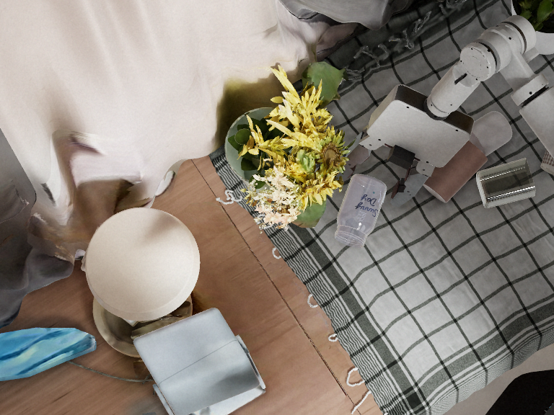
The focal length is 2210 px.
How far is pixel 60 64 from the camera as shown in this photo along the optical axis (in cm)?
343.9

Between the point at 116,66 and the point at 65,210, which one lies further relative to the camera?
the point at 65,210

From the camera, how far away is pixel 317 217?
3.963 metres

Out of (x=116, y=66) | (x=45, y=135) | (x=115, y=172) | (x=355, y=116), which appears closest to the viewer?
(x=116, y=66)

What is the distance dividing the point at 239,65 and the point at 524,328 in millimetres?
711

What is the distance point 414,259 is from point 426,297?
7.5 centimetres

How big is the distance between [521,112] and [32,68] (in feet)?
2.757

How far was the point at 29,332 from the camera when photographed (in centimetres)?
403.0

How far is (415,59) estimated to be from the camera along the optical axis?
4162 millimetres

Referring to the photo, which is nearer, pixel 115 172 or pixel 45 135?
pixel 45 135

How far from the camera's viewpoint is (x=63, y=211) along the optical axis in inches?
152.18

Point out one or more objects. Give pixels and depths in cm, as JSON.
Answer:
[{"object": "beige lamp", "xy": [151, 271], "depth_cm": 377.8}, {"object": "blue cloth", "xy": [19, 360], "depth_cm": 401.0}, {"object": "flower vase", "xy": [257, 143], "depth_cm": 386.2}, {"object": "clear bottle", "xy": [361, 197], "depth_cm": 401.9}, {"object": "clear glass", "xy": [499, 191], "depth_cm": 402.4}]

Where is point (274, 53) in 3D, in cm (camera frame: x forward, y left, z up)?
(385.1, 0.4, 26.9)

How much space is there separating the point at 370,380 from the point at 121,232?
54.8 cm

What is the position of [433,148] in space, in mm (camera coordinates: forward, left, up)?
(3870, -274, 104)

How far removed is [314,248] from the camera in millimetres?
4069

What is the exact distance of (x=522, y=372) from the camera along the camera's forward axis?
473.9 centimetres

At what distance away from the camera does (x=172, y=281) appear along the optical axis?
12.367 ft
